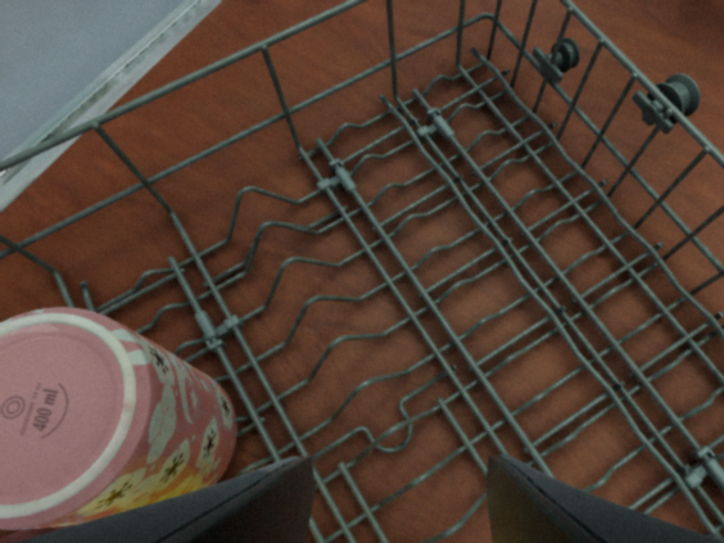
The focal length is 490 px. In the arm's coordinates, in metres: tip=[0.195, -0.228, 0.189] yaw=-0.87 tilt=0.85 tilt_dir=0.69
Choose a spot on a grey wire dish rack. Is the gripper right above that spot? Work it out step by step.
Grey wire dish rack: at (679, 93)
Where the gripper would land: (405, 462)
Offset right in the image ≈ 0.150 m
Offset up in the image ≈ 0.189 m
Image right, in the arm's axes = (cos(yaw), sin(yaw)) = (cos(-0.87), sin(-0.87)) = (0.645, -0.764)
Image up, in the arm's axes = (-sin(yaw), cos(yaw)) = (0.764, 0.645)
Move = offset right × image right + offset up × image up = 0.150 × (0.645, -0.764) + 0.189 × (0.764, 0.645) = (0.241, 0.007) m
Target = tip + move = (0.195, -0.228) + (0.241, 0.007) = (0.436, -0.221) m
Length of the move = √(0.241² + 0.007²) = 0.241 m
Lined up (within 0.02 m)? 0.241 ≥ 0.02, so no
